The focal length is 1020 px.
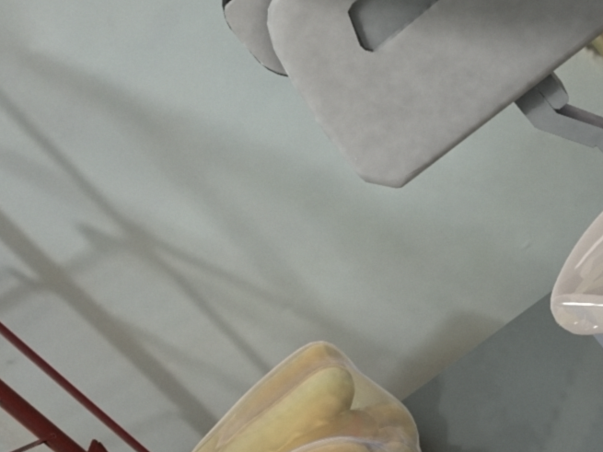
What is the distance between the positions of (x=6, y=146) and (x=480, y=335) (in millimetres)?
441

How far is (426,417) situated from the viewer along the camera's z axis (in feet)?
2.598

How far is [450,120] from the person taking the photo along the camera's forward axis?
12.45 inches

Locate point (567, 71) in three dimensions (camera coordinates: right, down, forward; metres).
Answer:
(0.212, -0.123, 0.822)

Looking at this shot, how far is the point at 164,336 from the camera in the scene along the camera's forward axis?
90.8 cm

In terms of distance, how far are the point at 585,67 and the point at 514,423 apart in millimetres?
295

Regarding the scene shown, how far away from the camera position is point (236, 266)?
34.72 inches

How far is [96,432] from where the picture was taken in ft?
3.109

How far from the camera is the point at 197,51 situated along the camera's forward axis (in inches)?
31.54

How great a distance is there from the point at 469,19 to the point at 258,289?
60.5 centimetres

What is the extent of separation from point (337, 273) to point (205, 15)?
0.250 metres

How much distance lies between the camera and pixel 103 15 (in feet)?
2.579

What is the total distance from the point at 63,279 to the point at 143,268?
2.76 inches

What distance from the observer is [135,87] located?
0.811m

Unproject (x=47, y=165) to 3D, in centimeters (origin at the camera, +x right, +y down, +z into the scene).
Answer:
(-20.8, -5.0, 83.5)

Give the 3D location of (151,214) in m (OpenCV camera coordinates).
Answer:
(-0.126, -0.010, 0.857)

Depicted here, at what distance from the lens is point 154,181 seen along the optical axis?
0.845 m

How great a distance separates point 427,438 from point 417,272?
170 millimetres
